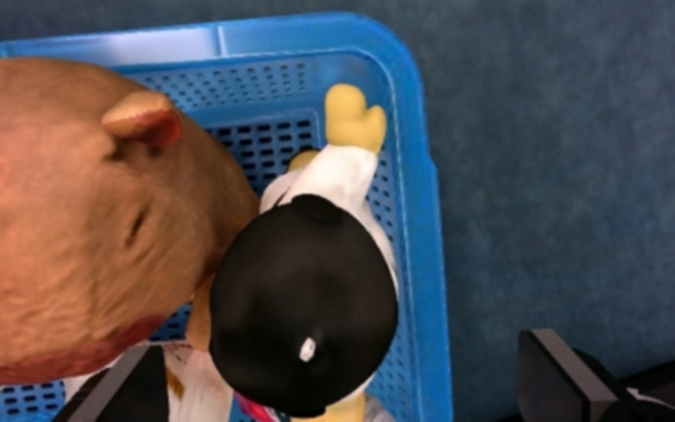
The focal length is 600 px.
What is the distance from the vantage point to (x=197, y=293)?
0.863ft

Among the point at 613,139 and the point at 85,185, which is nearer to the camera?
the point at 85,185

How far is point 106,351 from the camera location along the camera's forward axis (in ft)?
0.652

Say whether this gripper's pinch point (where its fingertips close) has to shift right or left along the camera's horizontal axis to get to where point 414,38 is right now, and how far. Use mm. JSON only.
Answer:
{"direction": "right", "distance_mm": 45}

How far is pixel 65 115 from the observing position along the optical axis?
0.597ft

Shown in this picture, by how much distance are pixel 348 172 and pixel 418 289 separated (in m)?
0.067

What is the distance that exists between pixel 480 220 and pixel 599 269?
90 millimetres

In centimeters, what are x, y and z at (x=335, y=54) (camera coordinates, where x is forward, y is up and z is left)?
(25.7, 6.7, 0.1)

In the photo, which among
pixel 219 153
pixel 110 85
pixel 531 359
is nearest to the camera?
pixel 531 359

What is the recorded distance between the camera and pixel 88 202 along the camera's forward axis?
181 millimetres

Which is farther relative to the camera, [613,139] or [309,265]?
[613,139]

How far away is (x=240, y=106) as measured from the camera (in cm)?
34.9

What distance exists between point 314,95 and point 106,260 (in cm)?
18.5

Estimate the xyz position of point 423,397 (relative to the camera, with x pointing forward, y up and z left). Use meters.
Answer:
(0.290, -0.090, -0.042)

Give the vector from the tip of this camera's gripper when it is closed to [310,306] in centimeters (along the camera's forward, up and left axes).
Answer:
(5.5, 0.6, 1.0)

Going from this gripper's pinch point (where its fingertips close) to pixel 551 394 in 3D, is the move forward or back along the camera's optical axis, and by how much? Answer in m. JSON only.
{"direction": "back", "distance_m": 0.029}

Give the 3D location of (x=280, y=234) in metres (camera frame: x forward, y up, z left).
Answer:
(0.212, -0.008, 0.020)

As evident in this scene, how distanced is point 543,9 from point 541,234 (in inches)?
5.53

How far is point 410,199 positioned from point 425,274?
0.036 m

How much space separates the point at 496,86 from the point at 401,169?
0.450 ft

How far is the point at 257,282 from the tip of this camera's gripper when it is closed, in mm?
66

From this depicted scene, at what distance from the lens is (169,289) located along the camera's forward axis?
22.0 centimetres

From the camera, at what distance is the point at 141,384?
12.7cm

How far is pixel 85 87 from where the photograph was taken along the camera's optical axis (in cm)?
19.4

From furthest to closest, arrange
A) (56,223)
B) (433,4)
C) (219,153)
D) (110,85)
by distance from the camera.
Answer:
(433,4)
(219,153)
(110,85)
(56,223)

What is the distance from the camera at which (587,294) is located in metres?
0.403

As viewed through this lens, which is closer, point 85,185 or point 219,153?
point 85,185
